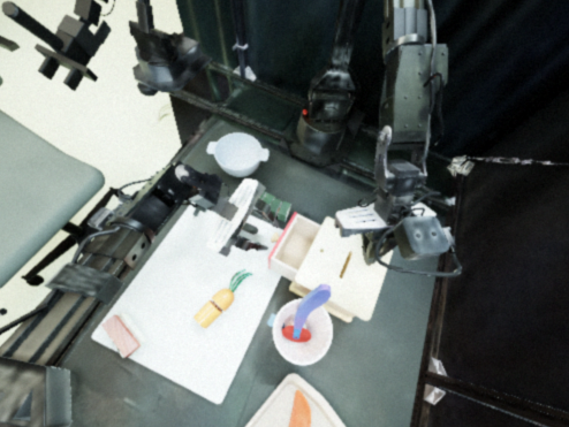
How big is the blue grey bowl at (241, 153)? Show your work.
True size ≈ 12.6 cm
Edges: (223, 135), (254, 170)
Size in pixels = √((254 - 223)² + (170 - 135)²) = 47 px
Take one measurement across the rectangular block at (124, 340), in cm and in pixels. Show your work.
True size ≈ 7.8 cm
Edges: (108, 318), (133, 352)
Size in pixels = √((133 - 108)² + (352 - 318)²) = 42 px
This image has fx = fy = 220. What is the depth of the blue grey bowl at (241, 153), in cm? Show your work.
Depth = focal length × true size / size in pixels = 220 × 12.6 / 47 = 59.0 cm
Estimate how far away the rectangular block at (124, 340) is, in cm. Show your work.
Depth = focal length × true size / size in pixels = 220 × 7.8 / 42 = 40.9 cm
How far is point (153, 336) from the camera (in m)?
0.43
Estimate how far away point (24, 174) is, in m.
0.71
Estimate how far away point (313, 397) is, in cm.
41.6
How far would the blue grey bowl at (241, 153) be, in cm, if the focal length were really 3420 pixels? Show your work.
Depth = focal length × true size / size in pixels = 3420 × 12.6 / 47 = 916.9 cm
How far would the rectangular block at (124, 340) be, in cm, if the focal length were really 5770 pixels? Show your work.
Depth = focal length × true size / size in pixels = 5770 × 7.8 / 42 = 1071.6 cm
